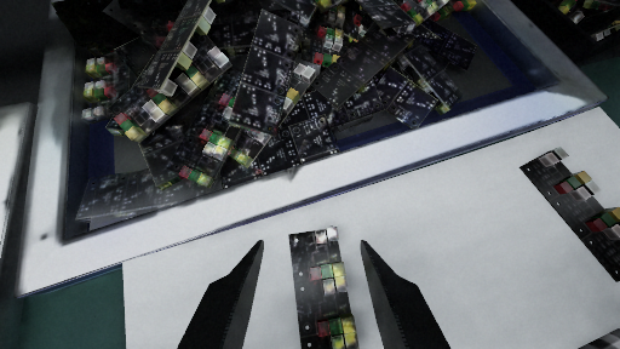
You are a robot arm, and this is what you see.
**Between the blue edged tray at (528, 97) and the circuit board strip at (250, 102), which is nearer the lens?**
the circuit board strip

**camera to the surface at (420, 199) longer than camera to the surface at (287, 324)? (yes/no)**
yes

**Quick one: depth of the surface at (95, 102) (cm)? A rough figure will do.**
~22 cm

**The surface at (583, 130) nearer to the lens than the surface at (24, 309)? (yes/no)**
no

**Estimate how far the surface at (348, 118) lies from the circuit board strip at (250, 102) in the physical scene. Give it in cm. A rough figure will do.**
~9 cm

